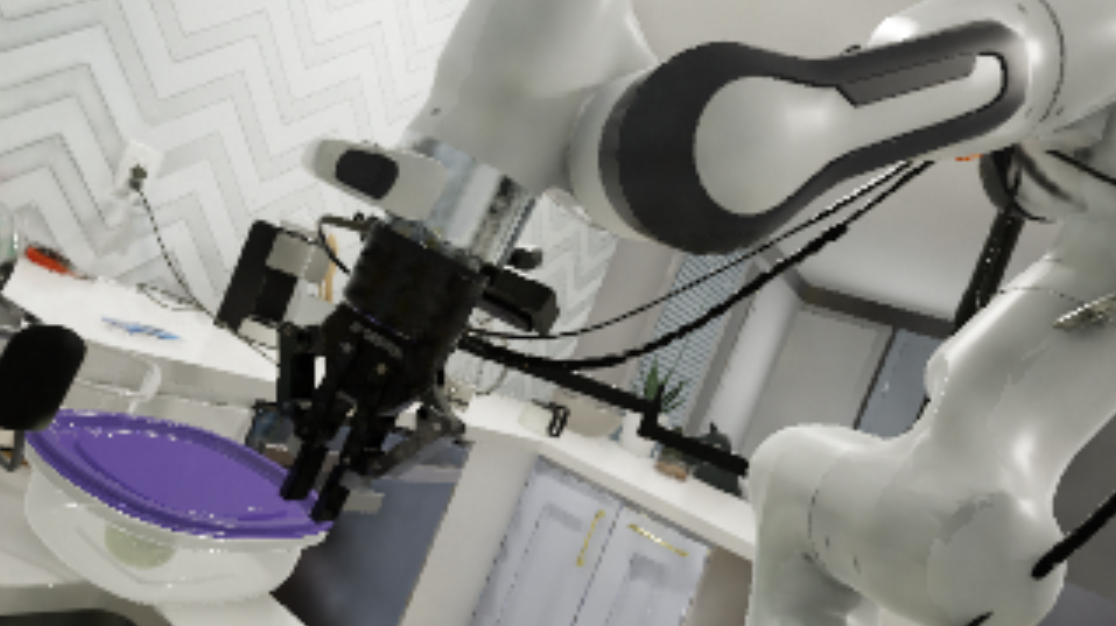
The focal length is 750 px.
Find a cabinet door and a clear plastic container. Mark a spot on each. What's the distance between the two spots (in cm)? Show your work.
Cabinet door: pixel (547, 529), depth ≈ 193.3 cm
Clear plastic container: pixel (236, 575), depth ≈ 43.6 cm
Difference in the image plane ≈ 43.7 cm
Depth difference = 193.3 - 43.6 = 149.7 cm
Total distance = sqrt(difference in the image plane^2 + depth difference^2) = sqrt(43.7^2 + 149.7^2) = 155.9 cm
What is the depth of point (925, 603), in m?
0.440
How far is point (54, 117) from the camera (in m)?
1.455
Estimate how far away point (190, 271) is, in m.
1.763
